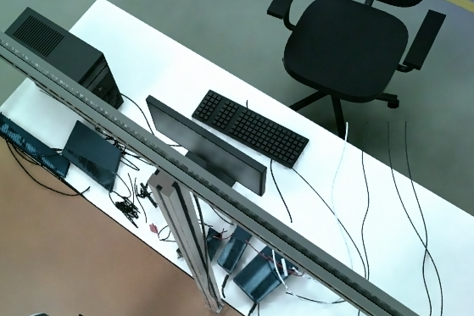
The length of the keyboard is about 0.43 m.
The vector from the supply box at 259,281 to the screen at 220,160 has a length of 0.43 m.
